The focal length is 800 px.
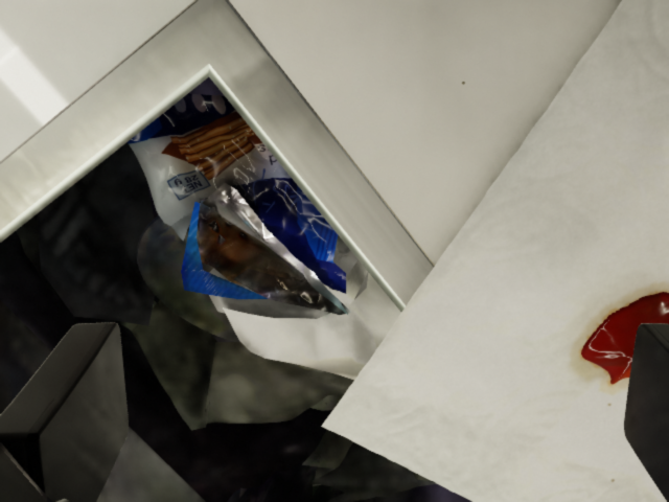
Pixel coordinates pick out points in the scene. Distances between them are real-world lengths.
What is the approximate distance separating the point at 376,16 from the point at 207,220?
213 millimetres

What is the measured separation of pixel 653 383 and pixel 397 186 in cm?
13.4

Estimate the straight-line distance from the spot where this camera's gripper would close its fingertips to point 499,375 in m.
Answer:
0.135

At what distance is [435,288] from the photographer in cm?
25.9

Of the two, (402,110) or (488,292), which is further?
(488,292)

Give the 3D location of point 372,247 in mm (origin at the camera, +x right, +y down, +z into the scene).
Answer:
(12, -1, 255)

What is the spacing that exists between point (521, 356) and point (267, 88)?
123 mm

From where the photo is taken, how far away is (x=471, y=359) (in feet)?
0.884

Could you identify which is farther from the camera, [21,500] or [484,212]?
[484,212]

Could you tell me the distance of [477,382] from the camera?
272mm

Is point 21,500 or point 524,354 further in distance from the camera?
point 524,354

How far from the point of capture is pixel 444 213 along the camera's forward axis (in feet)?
0.828

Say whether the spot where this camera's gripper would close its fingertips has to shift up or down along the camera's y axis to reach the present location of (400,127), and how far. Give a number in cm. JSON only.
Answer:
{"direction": "up", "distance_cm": 5.5}

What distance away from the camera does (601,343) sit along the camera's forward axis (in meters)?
0.266

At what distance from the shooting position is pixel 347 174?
0.807ft

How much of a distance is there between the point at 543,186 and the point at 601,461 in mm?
107

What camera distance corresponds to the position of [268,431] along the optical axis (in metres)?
0.625

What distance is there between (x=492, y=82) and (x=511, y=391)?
106 millimetres

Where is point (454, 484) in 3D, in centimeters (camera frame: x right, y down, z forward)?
(4.3, 8.4, 28.9)

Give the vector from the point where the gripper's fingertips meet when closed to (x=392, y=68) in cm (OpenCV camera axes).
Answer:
(1.0, -7.1, 8.7)

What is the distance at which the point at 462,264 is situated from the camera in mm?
256

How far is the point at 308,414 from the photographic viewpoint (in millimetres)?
623

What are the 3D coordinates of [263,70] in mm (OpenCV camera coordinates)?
(-21, -53, 234)

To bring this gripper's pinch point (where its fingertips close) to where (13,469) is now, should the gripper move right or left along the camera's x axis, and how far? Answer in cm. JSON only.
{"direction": "left", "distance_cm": 4.2}

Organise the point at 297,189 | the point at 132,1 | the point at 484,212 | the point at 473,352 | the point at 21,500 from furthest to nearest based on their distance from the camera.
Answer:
1. the point at 297,189
2. the point at 473,352
3. the point at 484,212
4. the point at 132,1
5. the point at 21,500

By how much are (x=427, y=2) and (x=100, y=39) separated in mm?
95

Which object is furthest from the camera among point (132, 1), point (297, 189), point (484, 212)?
point (297, 189)
